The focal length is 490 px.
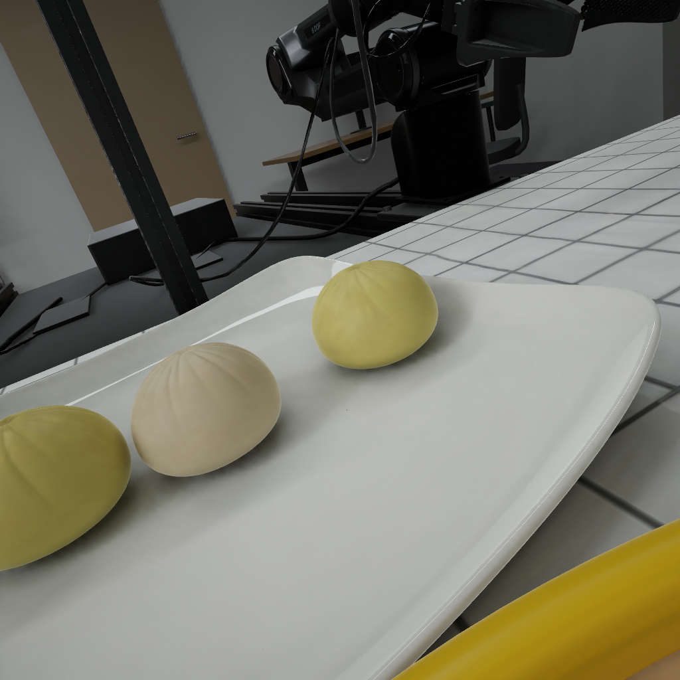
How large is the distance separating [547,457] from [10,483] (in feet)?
0.46

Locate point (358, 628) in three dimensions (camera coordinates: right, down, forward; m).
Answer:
(0.004, 0.058, 0.097)

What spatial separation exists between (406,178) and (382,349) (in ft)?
1.24

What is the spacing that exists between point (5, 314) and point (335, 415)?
860mm

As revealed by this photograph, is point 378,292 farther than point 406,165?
No

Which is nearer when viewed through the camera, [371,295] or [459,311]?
[371,295]

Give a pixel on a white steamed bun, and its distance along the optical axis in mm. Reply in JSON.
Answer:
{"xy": [232, 397], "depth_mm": 149}

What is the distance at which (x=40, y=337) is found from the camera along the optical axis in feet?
1.96

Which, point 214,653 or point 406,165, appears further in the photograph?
point 406,165

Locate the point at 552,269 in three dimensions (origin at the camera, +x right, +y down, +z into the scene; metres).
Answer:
(0.109, -0.036, 0.248)

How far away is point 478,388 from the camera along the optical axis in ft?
0.53

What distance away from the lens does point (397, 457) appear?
0.14 meters

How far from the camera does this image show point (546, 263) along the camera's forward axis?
0.26m

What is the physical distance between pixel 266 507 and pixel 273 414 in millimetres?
32

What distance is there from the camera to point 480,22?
12.50 inches

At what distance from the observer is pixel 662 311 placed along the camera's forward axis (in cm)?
18.3

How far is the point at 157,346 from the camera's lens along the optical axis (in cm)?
27.1

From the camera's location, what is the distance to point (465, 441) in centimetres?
13.9
